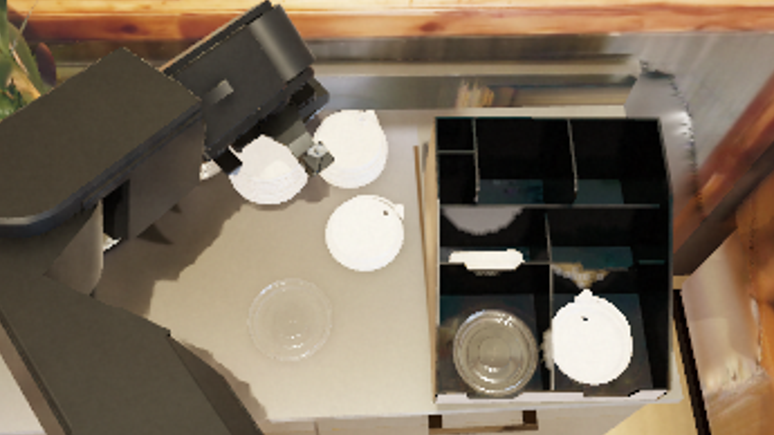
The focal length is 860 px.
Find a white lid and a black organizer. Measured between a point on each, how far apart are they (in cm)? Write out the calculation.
White lid: at (360, 238), depth ≈ 100.5 cm
Black organizer: at (620, 200), depth ≈ 106.5 cm
Gap across the image ≈ 32.0 cm
Depth gap = 106.5 - 100.5 = 6.0 cm
Distance = sqrt(gap across the image^2 + depth gap^2) = sqrt(32.0^2 + 6.0^2) = 32.6 cm
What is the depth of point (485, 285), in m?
0.97
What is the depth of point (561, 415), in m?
1.08
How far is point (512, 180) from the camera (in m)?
1.07
